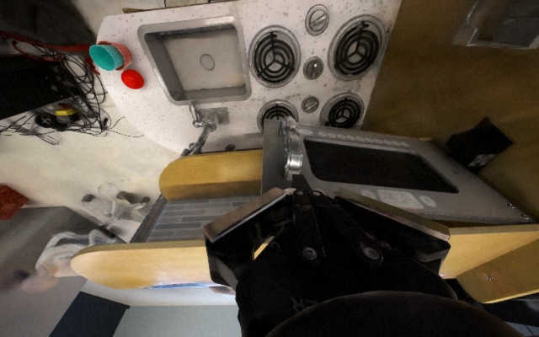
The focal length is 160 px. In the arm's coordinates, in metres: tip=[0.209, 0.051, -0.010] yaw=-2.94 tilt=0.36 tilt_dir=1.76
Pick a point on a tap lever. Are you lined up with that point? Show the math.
Tap lever: pixel (192, 109)
Going straight down, the gripper lands at: (295, 174)
Error right in the picture ≈ -0.249 m
Error up in the picture ≈ -0.072 m, after correcting for the viewing angle (in raw pixels, the point is above the landing spot)
Picture right, in the arm's axes = (cos(yaw), sin(yaw)) = (cos(-2.94), sin(-2.94)) = (-0.980, -0.200)
Picture up, in the arm's axes = (-sin(yaw), cos(yaw)) = (0.200, -0.980)
Move = error right * picture right + error up * picture up = -0.249 * (-0.980, -0.200) + (-0.072) * (0.200, -0.980) = (0.230, 0.120) m
Goal = tip + move = (0.209, 0.051) + (0.230, 0.120) = (0.439, 0.171) m
Length of the move = sqrt(0.230^2 + 0.120^2) = 0.259 m
Lined up (within 0.02 m)? 0.259 >= 0.02, so no
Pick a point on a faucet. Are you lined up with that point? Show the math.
Faucet: pixel (185, 152)
Going straight down, the gripper lands at: (295, 174)
Error right in the picture ≈ -0.259 m
Error up in the picture ≈ -0.151 m, after correcting for the viewing angle (in raw pixels, the point is above the landing spot)
Picture right, in the arm's axes = (cos(yaw), sin(yaw)) = (cos(-2.94), sin(-2.94)) = (-0.980, -0.200)
Picture up, in the arm's axes = (-sin(yaw), cos(yaw)) = (0.200, -0.980)
Move = error right * picture right + error up * picture up = -0.259 * (-0.980, -0.200) + (-0.151) * (0.200, -0.980) = (0.224, 0.200) m
Goal = tip + move = (0.209, 0.051) + (0.224, 0.200) = (0.433, 0.251) m
Length of the move = sqrt(0.224^2 + 0.200^2) = 0.300 m
Lined up (within 0.02 m)? 0.300 >= 0.02, so no
